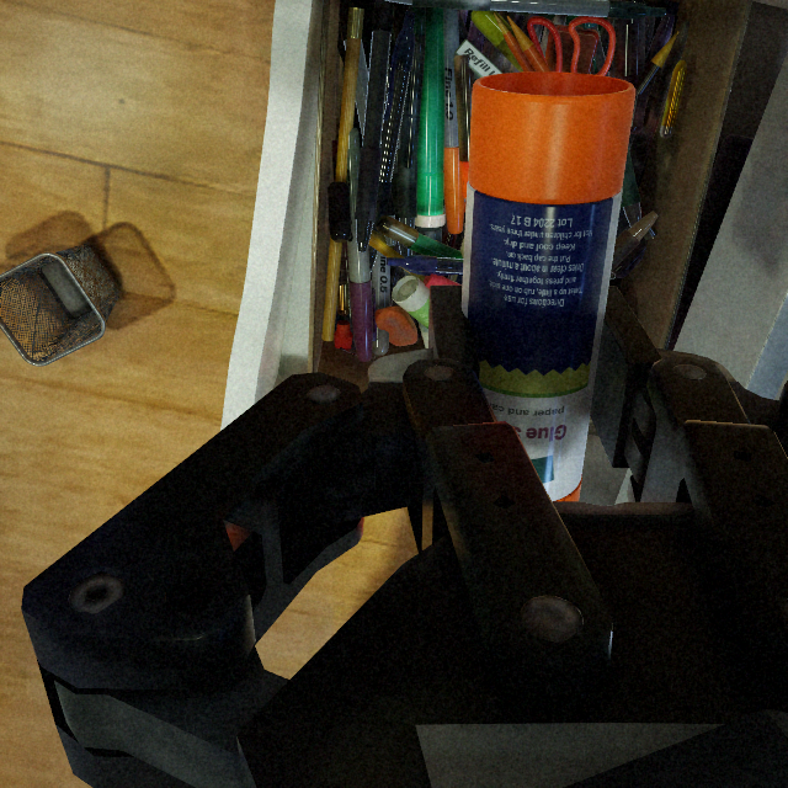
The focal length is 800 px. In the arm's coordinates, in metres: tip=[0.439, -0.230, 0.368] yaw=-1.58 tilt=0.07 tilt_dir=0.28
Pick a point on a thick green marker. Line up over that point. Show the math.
Thick green marker: at (430, 110)
Spot straight below the gripper: (448, 130)
Error right in the image: about -0.010 m
Error up in the image: about 0.011 m
Image right, in the arm's axes = (cos(yaw), sin(yaw)) = (cos(-1.58), sin(-1.58)) = (-0.009, -1.000)
Image up, in the arm's axes = (-sin(yaw), cos(yaw)) = (1.000, -0.009)
Move = error right * image right + error up * image up = -0.010 * (-0.009, -1.000) + 0.011 * (1.000, -0.009) = (0.011, 0.010) m
Goal = tip + move = (0.439, -0.230) + (0.011, 0.010) = (0.450, -0.220) m
Distance to move = sqrt(0.011^2 + 0.010^2) = 0.015 m
Lined up before the move (within 0.02 m)? 0.015 < 0.02, so yes
